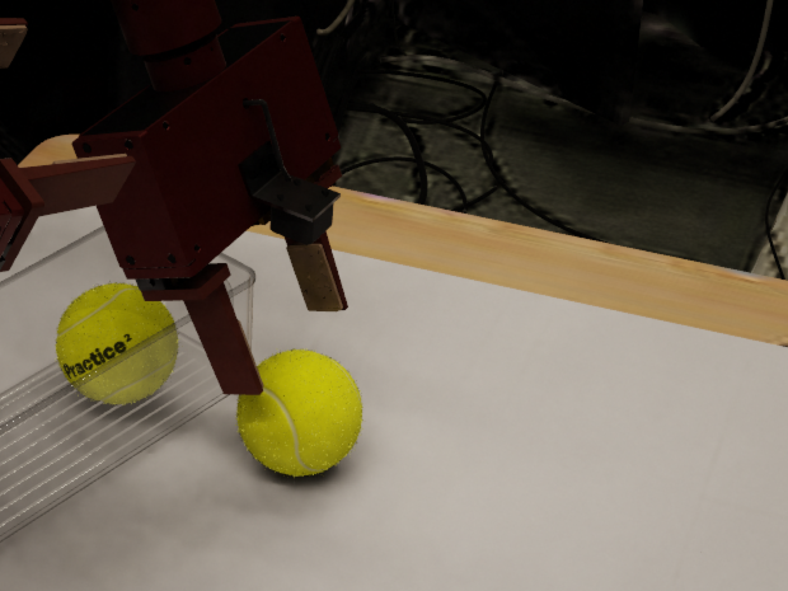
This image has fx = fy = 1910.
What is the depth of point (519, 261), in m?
1.215
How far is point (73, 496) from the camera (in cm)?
99.4
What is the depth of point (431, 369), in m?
1.088
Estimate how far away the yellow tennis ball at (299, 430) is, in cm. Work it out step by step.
Physical size ≈ 6.8 cm
Endpoints: (299, 347), (299, 477)
Size in pixels = 477 - 347 = 130 px
Depth = focal length · physical size / size in pixels = 1910 · 6.8 / 130 = 99.9 cm
